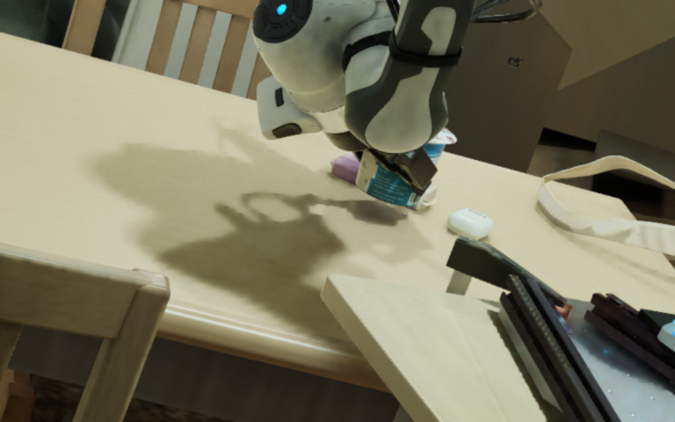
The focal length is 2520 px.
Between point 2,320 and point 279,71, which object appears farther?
point 279,71

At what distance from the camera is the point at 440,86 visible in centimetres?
239.7

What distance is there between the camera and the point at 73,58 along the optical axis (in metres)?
2.92

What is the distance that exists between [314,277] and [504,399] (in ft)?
1.90

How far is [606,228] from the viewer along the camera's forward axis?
2876mm

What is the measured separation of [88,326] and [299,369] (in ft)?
1.09

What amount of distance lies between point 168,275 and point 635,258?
758 millimetres

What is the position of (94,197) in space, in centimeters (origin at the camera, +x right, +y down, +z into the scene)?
(-24.0, -1.3, 248.8)

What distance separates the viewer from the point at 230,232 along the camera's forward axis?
2.52 meters

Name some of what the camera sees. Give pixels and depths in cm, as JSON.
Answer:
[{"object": "wooden chair", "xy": [67, 287], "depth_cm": 200.5}, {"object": "beige cloth tote bag", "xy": [665, 233], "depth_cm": 283.8}, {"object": "white earbud case", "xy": [470, 221], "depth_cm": 276.4}]

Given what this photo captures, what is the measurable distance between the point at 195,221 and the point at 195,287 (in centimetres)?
18.5

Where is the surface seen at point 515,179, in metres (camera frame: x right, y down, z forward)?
(0.216, -0.038, 3.062)

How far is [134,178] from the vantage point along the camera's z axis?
2.58 m

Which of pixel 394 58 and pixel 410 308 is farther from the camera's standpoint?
pixel 394 58

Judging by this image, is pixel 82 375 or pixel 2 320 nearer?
pixel 2 320

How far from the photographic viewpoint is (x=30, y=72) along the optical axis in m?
2.81

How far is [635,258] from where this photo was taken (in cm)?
291.4

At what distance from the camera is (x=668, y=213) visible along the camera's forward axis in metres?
4.68
